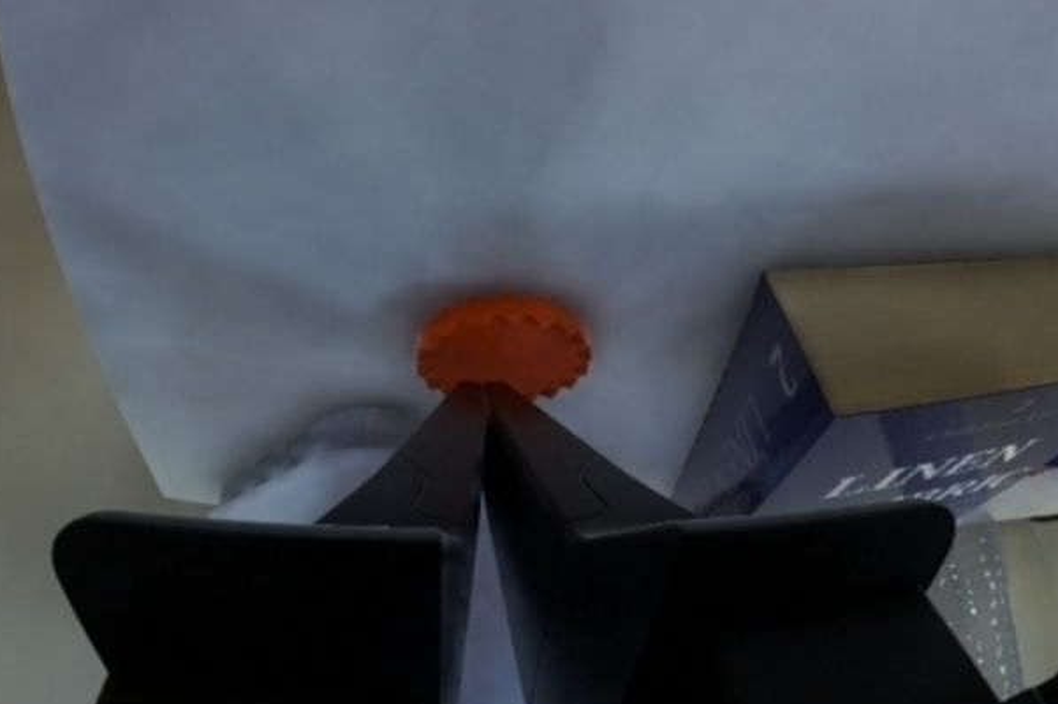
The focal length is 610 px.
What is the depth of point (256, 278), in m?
0.10
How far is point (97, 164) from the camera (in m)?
0.07
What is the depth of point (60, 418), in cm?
23.3
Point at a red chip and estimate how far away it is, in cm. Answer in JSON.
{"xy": [525, 338], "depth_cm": 10.4}
